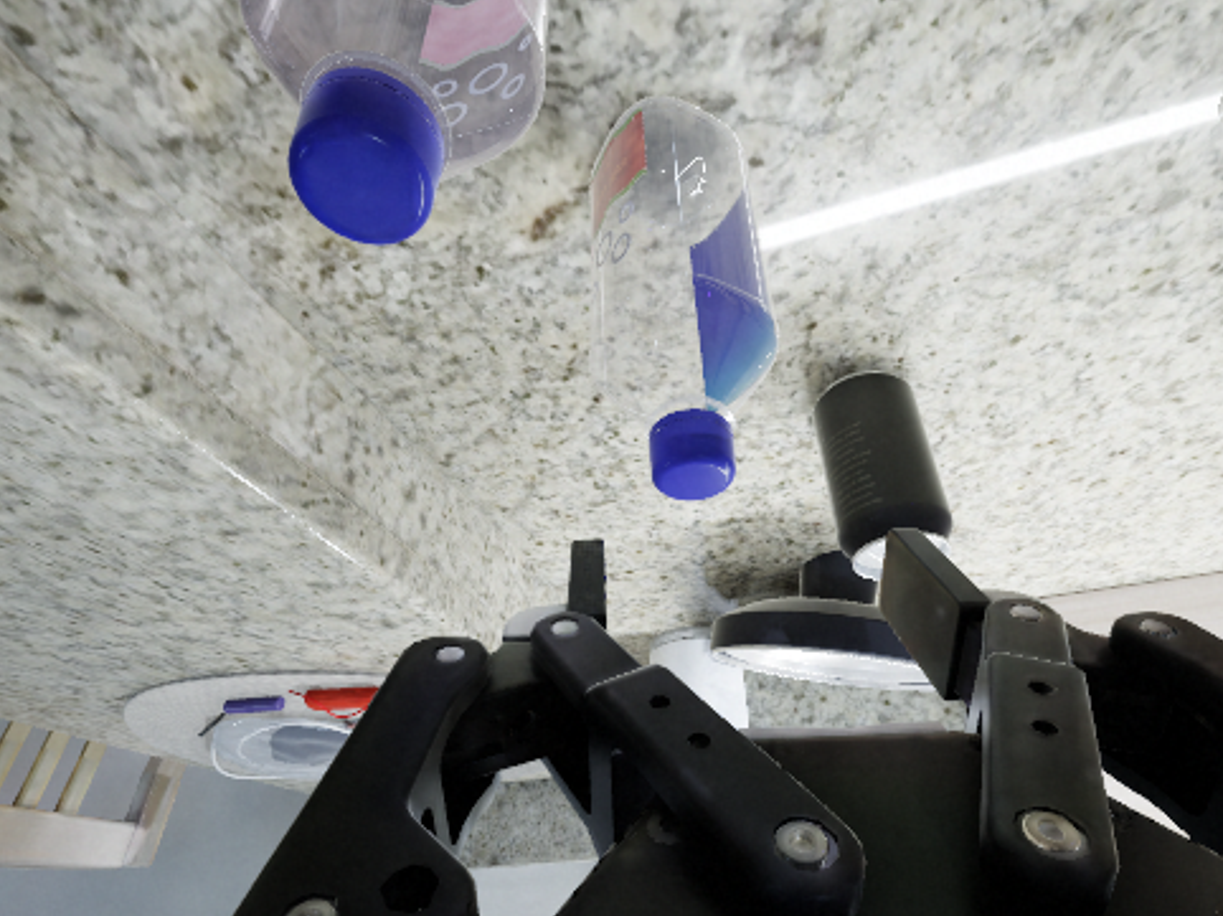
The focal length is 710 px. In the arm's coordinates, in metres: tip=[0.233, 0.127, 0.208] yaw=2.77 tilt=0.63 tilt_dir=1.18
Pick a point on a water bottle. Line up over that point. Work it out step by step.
Water bottle: at (648, 183)
Going straight down, the gripper lands at: (677, 58)
Error right in the picture ≈ -0.014 m
Error up in the picture ≈ -0.013 m
Picture right, in the arm's axes = (cos(yaw), sin(yaw)) = (cos(2.77), sin(2.77)) = (-0.932, 0.363)
Picture up, in the arm's axes = (-sin(yaw), cos(yaw)) = (-0.363, -0.932)
Move = error right * picture right + error up * picture up = -0.014 * (-0.932, 0.363) + (-0.013) * (-0.363, -0.932) = (0.018, 0.007) m
Goal = tip + move = (0.233, 0.127) + (0.018, 0.007) = (0.251, 0.134) m
Distance to move = sqrt(0.018^2 + 0.007^2) = 0.019 m
Lined up before the move (within 0.02 m)? 0.019 < 0.02, so yes
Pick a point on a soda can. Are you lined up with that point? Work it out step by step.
Soda can: at (874, 473)
Going straight down, the gripper lands at: (677, 58)
Error right in the picture ≈ 0.122 m
Error up in the picture ≈ -0.182 m
Picture right, in the arm's axes = (cos(yaw), sin(yaw)) = (cos(2.77), sin(2.77)) = (-0.932, 0.363)
Picture up, in the arm's axes = (-sin(yaw), cos(yaw)) = (-0.363, -0.932)
Move = error right * picture right + error up * picture up = 0.122 * (-0.932, 0.363) + (-0.182) * (-0.363, -0.932) = (-0.048, 0.214) m
Goal = tip + move = (0.233, 0.127) + (-0.048, 0.214) = (0.185, 0.341) m
Distance to move = sqrt((-0.048)^2 + 0.214^2) = 0.219 m
Lined up (within 0.02 m)? 0.219 >= 0.02, so no
